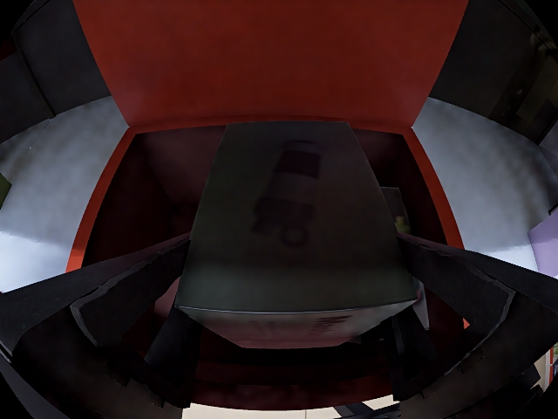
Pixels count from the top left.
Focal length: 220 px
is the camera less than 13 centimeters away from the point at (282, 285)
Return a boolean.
true
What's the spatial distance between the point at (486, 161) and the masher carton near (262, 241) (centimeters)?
Somewhere around 50.3 centimeters.
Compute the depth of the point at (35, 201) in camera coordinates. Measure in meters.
About 0.236 meters.
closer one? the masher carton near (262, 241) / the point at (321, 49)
Closer: the masher carton near (262, 241)
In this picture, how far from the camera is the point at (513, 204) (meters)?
Approximately 0.255 meters.
